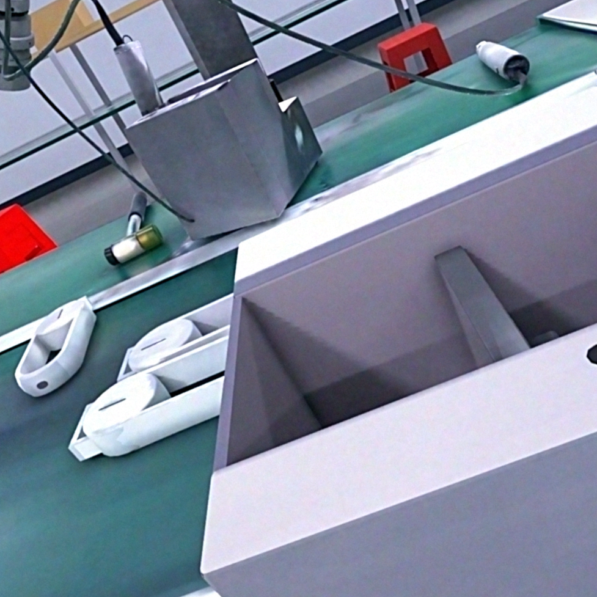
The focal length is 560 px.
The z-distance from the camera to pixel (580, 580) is 9.5 centimetres.
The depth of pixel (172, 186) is 65.4 centimetres.
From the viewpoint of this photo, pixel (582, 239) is 15.7 centimetres away.
